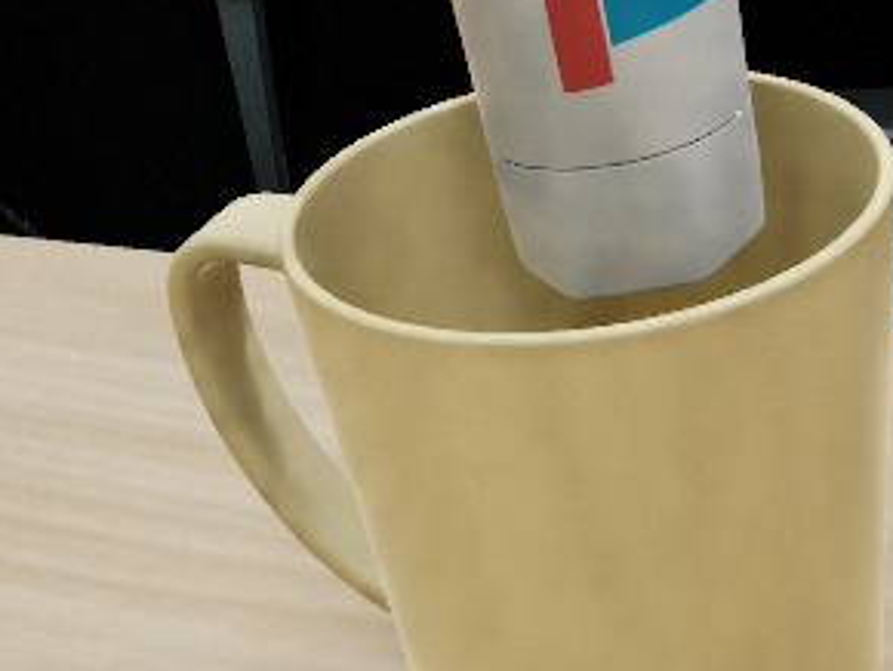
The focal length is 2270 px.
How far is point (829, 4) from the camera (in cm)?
203.3
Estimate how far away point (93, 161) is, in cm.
174.1
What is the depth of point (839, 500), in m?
0.315
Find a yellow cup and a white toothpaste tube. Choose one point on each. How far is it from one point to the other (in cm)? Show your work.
Yellow cup: pixel (512, 487), depth ≈ 29.9 cm
White toothpaste tube: pixel (589, 69), depth ≈ 29.3 cm
Gap across the image ≈ 5.5 cm
Depth gap = 29.9 − 29.3 = 0.6 cm
Distance = √(gap across the image² + depth gap²) = √(5.5² + 0.6²) = 5.5 cm
